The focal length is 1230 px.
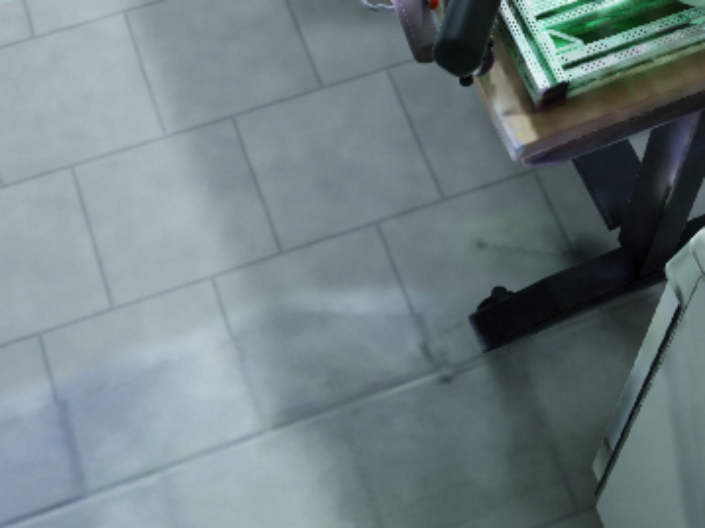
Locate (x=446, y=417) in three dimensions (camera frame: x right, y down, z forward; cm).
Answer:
(15.7, 25.4, 203.0)

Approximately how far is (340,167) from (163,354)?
1.529 ft

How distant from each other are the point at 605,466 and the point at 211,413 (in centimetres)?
66.1

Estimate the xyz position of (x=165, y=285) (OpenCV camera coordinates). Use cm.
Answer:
(-32.4, 3.8, 216.7)

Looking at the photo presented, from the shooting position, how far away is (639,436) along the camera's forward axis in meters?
1.551

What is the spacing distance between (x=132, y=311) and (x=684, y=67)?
1.097 m

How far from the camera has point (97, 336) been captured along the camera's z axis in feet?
6.994

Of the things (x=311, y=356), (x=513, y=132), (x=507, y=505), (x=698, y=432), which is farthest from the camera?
(x=311, y=356)

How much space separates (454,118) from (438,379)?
519mm

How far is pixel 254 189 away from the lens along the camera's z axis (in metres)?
2.241

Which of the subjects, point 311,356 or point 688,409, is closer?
point 688,409

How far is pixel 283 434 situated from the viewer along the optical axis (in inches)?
80.08

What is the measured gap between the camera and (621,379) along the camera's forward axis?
6.689 feet

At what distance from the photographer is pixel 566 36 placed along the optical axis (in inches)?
55.94

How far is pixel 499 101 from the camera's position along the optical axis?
4.695ft

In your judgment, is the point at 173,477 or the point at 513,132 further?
the point at 173,477

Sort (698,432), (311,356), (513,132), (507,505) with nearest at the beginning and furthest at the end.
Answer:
(698,432) < (513,132) < (507,505) < (311,356)

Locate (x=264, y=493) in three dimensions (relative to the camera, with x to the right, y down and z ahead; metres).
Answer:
(-0.142, 0.371, 1.993)

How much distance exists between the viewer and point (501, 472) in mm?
1983

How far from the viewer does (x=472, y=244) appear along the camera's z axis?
2166 mm

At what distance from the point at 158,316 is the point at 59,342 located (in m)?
0.169

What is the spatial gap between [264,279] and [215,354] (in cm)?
15.9

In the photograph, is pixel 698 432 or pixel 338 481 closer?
pixel 698 432
